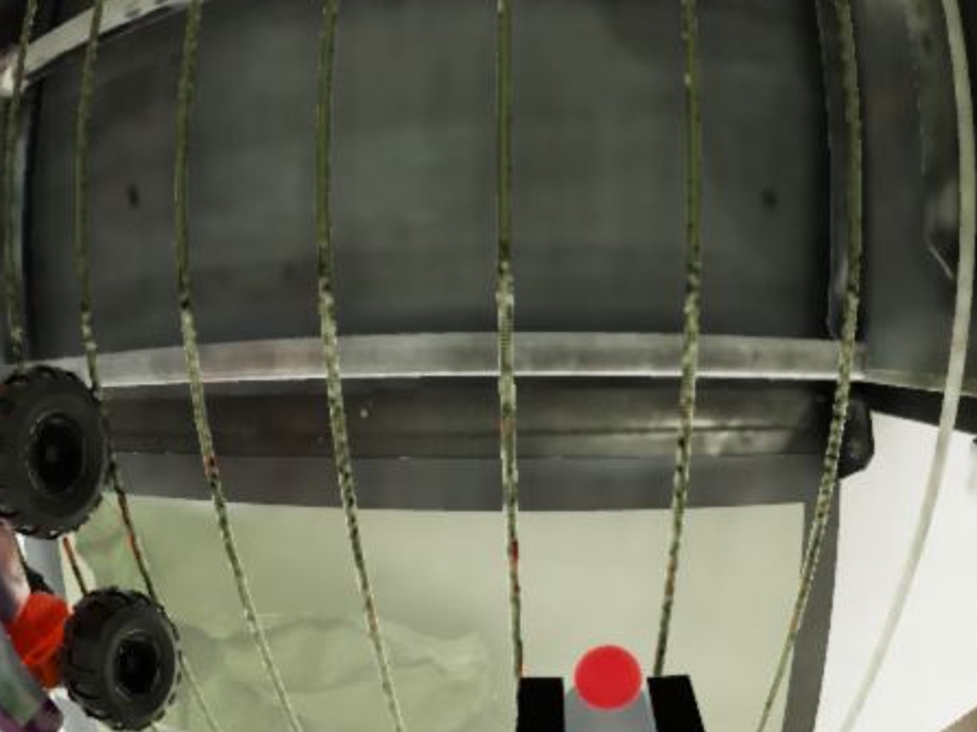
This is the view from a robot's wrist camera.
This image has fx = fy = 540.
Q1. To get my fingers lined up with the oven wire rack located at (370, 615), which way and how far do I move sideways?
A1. Close to 37 millimetres to the left.

